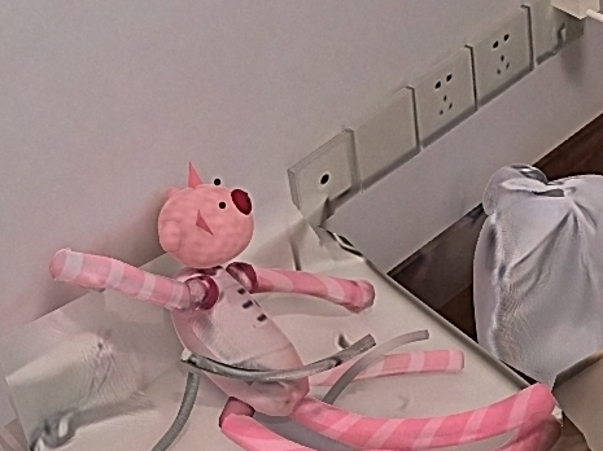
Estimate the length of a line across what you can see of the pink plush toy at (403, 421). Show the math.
Actual size ≈ 32.7 cm
Endpoints: (219, 425), (558, 419)
Size in pixels = √((558 − 219)² + (425 − 419)²) = 339 px
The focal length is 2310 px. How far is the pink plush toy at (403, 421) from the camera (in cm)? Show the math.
Depth = focal length × actual size / size in pixels = 2310 × 32.7 / 339 = 222.8 cm
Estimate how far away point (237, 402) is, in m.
2.235
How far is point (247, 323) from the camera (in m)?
2.218
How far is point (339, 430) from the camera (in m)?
2.209
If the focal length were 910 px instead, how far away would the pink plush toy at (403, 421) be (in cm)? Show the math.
Depth = focal length × actual size / size in pixels = 910 × 32.7 / 339 = 87.8 cm
